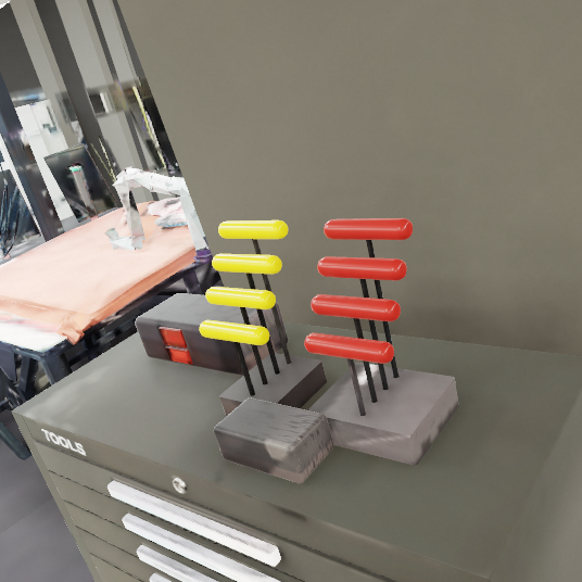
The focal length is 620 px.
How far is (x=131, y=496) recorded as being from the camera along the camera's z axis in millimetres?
721

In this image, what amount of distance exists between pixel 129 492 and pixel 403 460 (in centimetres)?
34.3

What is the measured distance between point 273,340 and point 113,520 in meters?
0.32

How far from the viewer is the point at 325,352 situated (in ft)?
1.89

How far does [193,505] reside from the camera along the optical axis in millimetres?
660

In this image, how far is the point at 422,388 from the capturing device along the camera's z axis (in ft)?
2.01

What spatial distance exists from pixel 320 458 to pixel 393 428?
0.264 feet

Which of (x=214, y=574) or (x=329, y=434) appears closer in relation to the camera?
(x=329, y=434)

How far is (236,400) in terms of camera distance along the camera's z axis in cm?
69.1

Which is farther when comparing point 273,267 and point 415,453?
point 273,267

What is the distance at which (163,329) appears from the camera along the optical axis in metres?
0.85

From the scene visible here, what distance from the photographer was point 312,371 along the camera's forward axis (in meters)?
0.71

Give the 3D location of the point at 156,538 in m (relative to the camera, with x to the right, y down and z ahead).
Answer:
(-0.158, 0.292, 0.730)

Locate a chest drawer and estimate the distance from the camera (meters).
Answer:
(339, 572), 0.547 meters

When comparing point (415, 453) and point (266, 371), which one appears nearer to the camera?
point (415, 453)

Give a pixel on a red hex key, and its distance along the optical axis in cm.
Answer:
(383, 268), 55.2 cm

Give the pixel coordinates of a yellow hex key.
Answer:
[235, 265]

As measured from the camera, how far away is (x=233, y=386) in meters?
0.72

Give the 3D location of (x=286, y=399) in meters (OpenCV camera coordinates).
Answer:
(-0.005, 0.119, 0.676)

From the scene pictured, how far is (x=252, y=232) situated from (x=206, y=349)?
0.21 m
